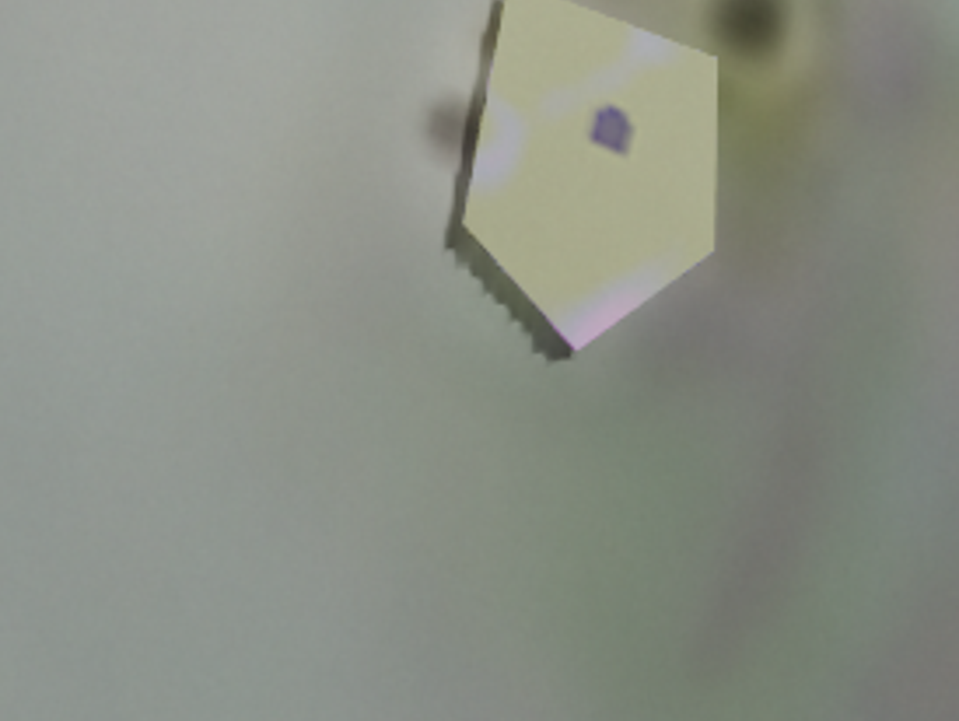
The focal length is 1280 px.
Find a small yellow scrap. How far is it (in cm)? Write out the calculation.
Pixel: (617, 176)
Edge pixels: (566, 339), (626, 24)
Span in the image = √((626 - 566)² + (339 - 24)²) = 321 px
Physical span ≈ 2.6 cm
Depth = focal length · physical span / span in the image = 1280 · 2.6 / 321 = 10.4 cm
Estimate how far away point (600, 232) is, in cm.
10.1
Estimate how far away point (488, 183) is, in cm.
9.7
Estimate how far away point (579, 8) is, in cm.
10.3
